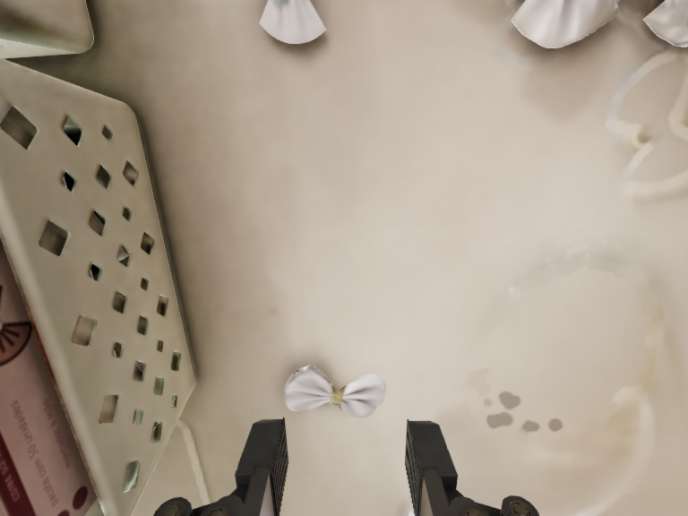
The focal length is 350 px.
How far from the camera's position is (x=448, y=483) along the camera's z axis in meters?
0.08

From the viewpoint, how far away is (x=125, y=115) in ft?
0.37

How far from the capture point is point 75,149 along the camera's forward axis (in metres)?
0.09

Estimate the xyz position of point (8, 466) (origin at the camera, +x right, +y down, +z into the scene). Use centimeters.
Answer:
(-6.6, 4.1, 6.8)

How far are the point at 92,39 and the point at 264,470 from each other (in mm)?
139

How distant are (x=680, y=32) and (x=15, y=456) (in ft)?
0.69

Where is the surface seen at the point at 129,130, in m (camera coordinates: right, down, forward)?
(-0.071, -0.042, 0.115)

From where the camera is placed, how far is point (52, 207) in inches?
3.14

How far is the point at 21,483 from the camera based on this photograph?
0.07m

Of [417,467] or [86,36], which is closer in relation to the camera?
[417,467]

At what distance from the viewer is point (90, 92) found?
99mm

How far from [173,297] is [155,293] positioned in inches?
0.56

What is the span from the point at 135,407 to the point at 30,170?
7.2cm

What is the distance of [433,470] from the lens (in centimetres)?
8.3

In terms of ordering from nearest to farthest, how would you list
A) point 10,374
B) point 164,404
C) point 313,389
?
1. point 10,374
2. point 164,404
3. point 313,389

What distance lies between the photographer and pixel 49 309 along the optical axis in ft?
0.25

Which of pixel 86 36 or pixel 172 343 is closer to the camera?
pixel 86 36
